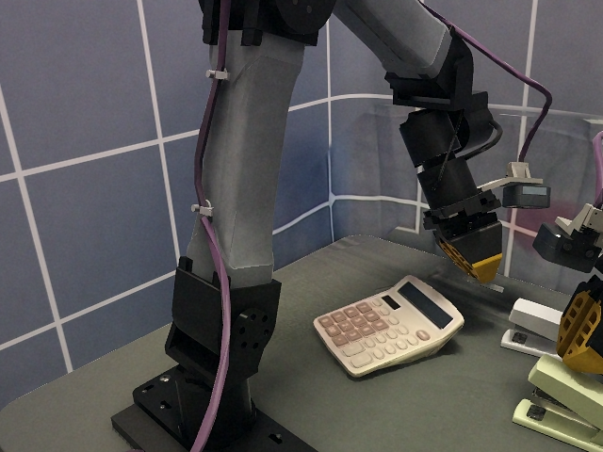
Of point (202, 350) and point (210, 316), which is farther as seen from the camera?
point (202, 350)

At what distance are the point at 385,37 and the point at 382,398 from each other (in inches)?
13.72

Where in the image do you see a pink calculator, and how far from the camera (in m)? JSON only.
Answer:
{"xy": [406, 335], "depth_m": 0.601}

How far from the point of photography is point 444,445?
477 millimetres

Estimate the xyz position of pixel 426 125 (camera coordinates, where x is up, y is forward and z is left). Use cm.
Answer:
(11.1, 59.6, -13.8)

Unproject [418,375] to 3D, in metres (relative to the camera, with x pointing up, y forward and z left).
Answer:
(-0.157, 0.568, -0.123)

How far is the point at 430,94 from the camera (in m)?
0.59

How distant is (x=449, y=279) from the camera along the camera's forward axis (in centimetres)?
75.7

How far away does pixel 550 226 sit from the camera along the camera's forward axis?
46.4 cm

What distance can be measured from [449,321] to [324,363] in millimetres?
145

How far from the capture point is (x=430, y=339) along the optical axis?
58.9 centimetres

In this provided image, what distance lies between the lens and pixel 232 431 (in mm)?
462

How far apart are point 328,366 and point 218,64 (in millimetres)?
344

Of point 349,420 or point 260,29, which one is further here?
point 349,420

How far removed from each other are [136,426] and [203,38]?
35.1 centimetres

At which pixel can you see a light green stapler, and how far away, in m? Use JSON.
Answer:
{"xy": [572, 413], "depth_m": 0.468}

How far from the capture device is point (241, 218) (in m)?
0.42

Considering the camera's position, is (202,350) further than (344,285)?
No

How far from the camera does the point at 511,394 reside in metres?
0.54
